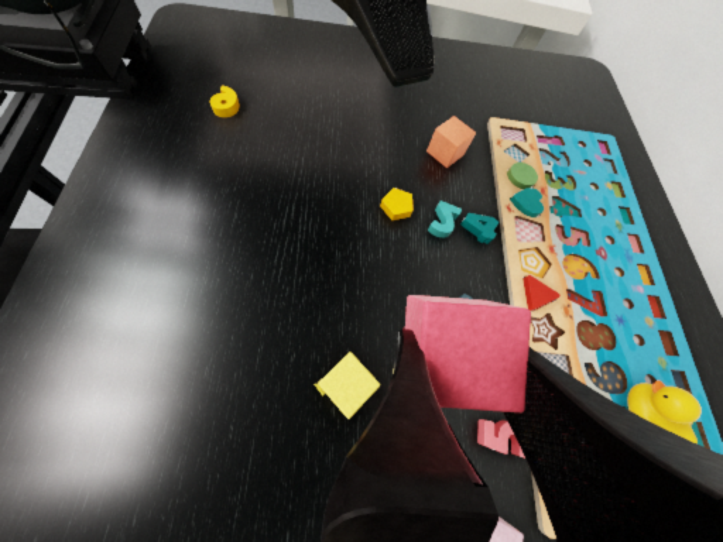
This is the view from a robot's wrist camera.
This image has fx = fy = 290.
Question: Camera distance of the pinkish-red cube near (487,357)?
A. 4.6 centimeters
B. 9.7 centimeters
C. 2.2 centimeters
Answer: B.

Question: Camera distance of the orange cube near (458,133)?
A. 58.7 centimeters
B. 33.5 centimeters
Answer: B.

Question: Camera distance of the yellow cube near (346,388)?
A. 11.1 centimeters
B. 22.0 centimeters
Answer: B.

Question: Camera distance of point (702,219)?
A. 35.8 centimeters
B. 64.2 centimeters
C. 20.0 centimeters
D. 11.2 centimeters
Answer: A.

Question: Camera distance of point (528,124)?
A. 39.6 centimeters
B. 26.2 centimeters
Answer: A.

